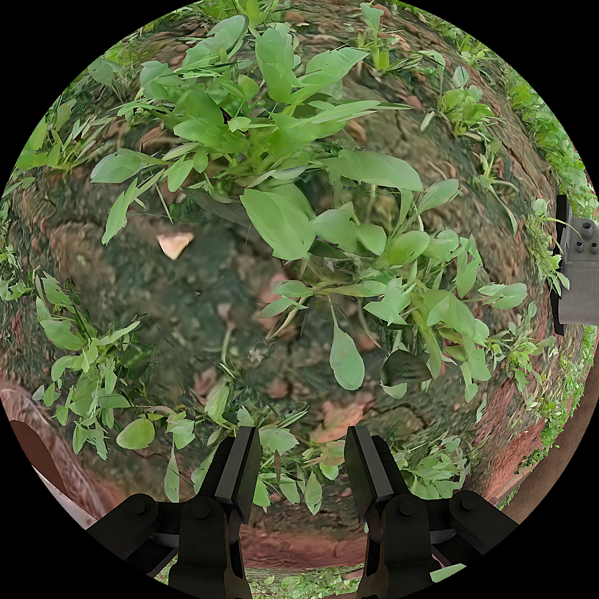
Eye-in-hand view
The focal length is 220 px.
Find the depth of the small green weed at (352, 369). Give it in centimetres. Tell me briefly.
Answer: The small green weed at (352, 369) sits about 9.4 cm away.
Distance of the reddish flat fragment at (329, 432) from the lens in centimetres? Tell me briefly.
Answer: Roughly 12.8 cm from the viewpoint.
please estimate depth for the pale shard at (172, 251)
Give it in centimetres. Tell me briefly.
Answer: 10.0 cm, roughly.
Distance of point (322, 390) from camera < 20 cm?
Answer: yes
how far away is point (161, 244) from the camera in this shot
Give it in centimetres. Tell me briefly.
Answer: 9.8 cm.
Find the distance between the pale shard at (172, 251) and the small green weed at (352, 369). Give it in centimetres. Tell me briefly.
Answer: It comes to 10.8 cm.
